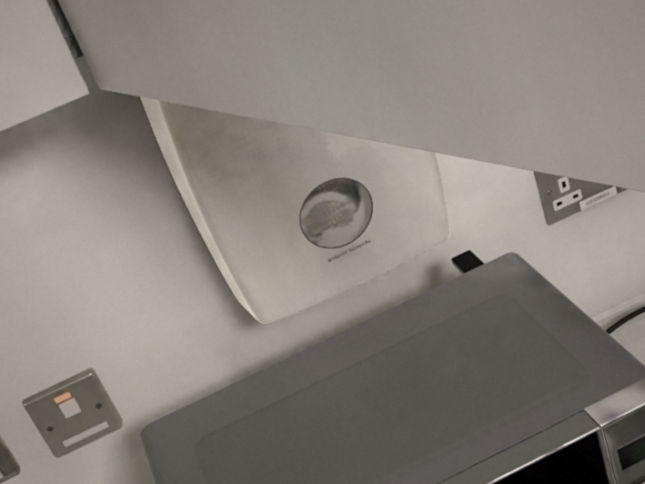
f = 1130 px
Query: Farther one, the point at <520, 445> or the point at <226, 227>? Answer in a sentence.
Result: Seen from the camera, of the point at <520, 445> and the point at <226, 227> the further one is the point at <226, 227>.
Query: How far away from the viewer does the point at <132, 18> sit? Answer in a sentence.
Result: The depth of the point at <132, 18> is 74.4 centimeters.
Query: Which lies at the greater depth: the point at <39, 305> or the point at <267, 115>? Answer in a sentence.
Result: Of the point at <39, 305> and the point at <267, 115>, the more distant from the viewpoint is the point at <39, 305>.
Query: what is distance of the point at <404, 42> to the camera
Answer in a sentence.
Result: The camera sees the point at <404, 42> at a depth of 56.8 centimeters.
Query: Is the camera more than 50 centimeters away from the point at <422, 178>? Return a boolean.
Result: true
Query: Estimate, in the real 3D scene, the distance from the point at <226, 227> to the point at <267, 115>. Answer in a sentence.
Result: From the point at <226, 227> to the point at <267, 115> it is 41.0 centimeters.
